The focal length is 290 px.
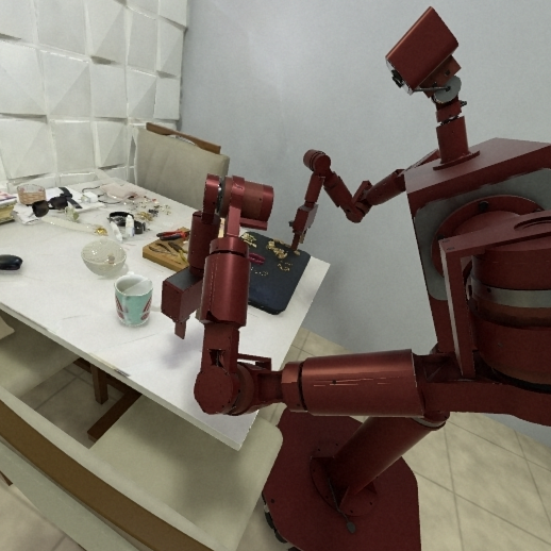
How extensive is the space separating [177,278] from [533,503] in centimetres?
203.9

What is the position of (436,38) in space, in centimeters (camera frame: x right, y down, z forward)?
(21.9, -32.7, 49.2)

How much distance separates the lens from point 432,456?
1.489 meters

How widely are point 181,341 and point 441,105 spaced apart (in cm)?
67.2

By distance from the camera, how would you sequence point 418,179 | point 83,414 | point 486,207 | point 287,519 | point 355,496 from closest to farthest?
point 486,207, point 418,179, point 287,519, point 355,496, point 83,414

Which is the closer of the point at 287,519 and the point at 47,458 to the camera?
the point at 47,458

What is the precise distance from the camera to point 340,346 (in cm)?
203.4

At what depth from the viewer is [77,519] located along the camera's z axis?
0.837 feet

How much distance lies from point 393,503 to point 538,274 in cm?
113.7

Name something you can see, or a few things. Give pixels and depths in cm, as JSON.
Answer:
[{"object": "chair", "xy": [181, 507], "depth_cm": 58.8}, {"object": "black mat", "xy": [281, 286], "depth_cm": 96.2}, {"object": "lidded bowl", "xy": [104, 247], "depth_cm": 75.4}, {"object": "green mug", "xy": [138, 300], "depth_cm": 61.3}]

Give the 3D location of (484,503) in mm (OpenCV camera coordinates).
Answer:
(956, 1082, 1358)

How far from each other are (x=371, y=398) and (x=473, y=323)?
0.119m

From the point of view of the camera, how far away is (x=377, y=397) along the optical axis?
309 millimetres

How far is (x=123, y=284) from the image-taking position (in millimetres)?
656

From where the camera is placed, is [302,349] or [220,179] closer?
[220,179]

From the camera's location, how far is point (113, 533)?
23.3 centimetres

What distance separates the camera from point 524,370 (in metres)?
0.255

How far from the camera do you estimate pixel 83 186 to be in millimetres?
1248
